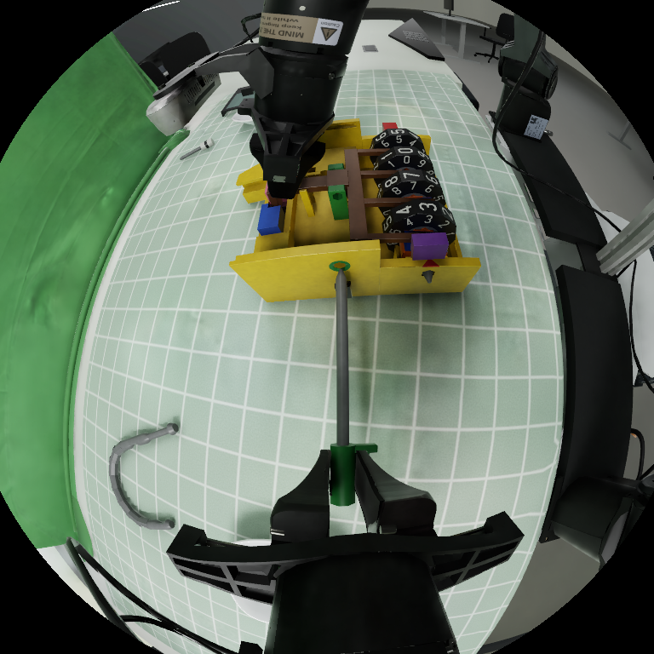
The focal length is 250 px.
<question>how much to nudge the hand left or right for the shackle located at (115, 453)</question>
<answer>The off-center distance of the shackle located at (115, 453) from the gripper centerline is 291 millimeters to the left.</answer>
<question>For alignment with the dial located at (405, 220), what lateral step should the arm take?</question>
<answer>Lining my fingers up with the dial located at (405, 220) takes a sideways move of 52 millimeters to the right.</answer>
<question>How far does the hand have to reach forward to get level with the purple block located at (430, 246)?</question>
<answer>Only counting the approach direction, the purple block located at (430, 246) is forward of the fingertip plane by 25 millimeters.</answer>
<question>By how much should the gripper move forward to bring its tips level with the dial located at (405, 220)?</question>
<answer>Depth-wise, along the approach, the dial located at (405, 220) lies in front of the fingers by 45 millimeters.</answer>
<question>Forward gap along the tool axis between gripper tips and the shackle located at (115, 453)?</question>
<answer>The along-axis distance from the fingertips to the shackle located at (115, 453) works out to 68 millimeters.</answer>
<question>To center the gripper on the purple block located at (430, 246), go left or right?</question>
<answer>The lateral correction needed for the purple block located at (430, 246) is to the right.</answer>
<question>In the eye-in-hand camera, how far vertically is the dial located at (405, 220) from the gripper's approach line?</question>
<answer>In the gripper's own frame, the dial located at (405, 220)'s up/down displacement from the approach line is 172 millimeters up.</answer>
